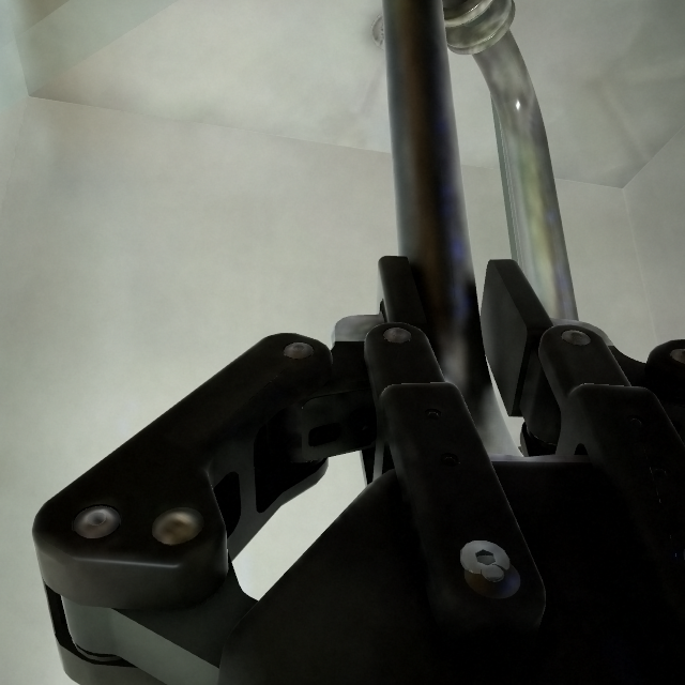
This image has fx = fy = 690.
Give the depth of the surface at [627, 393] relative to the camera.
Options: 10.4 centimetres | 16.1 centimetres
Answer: 10.4 centimetres
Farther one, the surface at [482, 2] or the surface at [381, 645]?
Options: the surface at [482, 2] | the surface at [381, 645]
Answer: the surface at [482, 2]
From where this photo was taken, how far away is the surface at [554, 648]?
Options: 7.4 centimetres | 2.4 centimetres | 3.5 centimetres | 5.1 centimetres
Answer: 7.4 centimetres
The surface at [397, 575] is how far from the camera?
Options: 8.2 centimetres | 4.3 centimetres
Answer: 8.2 centimetres
